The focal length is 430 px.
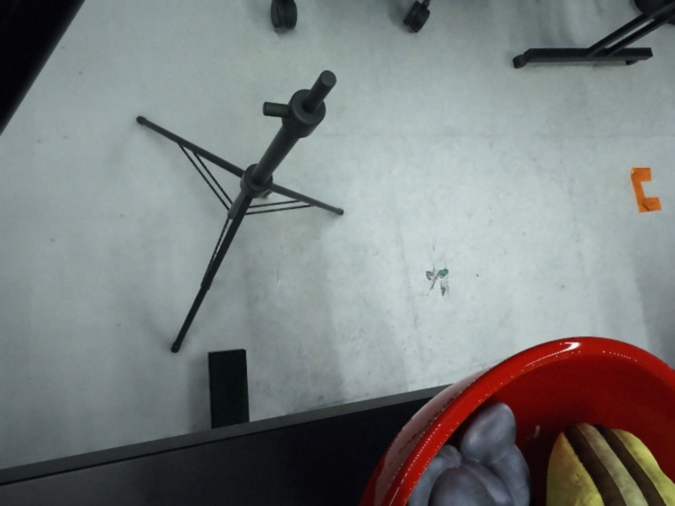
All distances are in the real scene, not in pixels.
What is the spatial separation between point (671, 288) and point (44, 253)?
1760 millimetres

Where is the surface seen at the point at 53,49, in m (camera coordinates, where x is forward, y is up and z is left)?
(0.094, 0.045, 0.062)

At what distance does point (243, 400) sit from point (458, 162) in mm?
800

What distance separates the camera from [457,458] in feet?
0.48

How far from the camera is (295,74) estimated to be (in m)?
1.00

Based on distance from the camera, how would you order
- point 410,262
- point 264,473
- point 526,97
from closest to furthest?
1. point 264,473
2. point 410,262
3. point 526,97

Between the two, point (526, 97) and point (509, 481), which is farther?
point (526, 97)

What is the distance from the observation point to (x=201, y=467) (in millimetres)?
192

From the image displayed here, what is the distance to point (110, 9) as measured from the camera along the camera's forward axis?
87.0 centimetres

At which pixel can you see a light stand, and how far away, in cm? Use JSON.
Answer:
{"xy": [309, 112], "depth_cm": 38.0}

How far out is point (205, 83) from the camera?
3.028ft

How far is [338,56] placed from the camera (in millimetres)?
1054

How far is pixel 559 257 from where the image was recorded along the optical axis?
4.087 ft

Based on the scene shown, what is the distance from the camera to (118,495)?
0.18 m

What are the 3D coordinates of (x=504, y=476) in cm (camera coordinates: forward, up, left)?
(14.7, -7.7, -5.7)

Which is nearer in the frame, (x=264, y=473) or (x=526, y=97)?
(x=264, y=473)

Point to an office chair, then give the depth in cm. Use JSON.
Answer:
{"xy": [281, 11], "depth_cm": 94.9}

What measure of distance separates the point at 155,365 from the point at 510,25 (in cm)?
133.7

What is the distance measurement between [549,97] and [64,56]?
1280mm
